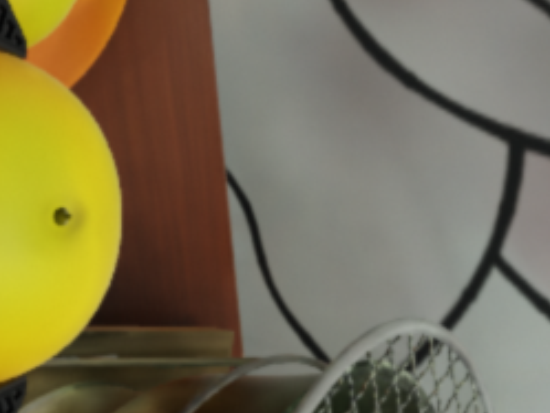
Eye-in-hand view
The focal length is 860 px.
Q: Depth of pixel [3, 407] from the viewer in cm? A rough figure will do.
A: 18 cm
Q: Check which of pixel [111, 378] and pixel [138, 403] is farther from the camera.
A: pixel [111, 378]
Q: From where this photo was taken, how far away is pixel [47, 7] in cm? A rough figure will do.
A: 30 cm
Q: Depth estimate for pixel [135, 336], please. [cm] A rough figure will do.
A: 40 cm
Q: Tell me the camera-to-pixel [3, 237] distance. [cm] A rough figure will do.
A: 16 cm
